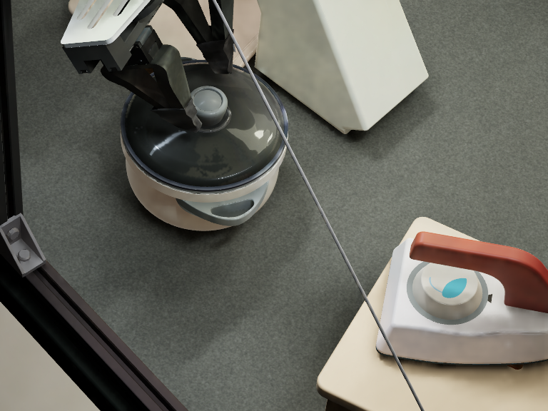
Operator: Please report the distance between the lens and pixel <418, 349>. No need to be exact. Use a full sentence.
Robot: The estimated depth of pixel <418, 349> from the camera is 1.2 metres.
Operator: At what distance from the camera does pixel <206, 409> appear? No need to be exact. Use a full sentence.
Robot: The distance between the camera and pixel <206, 409> comes out to 1.3 metres.
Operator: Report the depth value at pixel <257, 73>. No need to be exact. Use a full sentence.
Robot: In camera coordinates, pixel <257, 73> has a depth of 1.5 metres.
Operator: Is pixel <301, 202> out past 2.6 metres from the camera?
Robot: nope
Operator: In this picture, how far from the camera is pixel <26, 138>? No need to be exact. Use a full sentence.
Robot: The distance between the camera and pixel <26, 138> comes out to 1.4 metres.
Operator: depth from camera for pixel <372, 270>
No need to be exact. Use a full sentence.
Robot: From the viewpoint of this photo, pixel <372, 270> is 1.4 metres away.
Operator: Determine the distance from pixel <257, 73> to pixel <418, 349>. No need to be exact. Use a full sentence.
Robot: The distance from pixel <257, 73> to pixel <418, 349> is 0.4 metres.
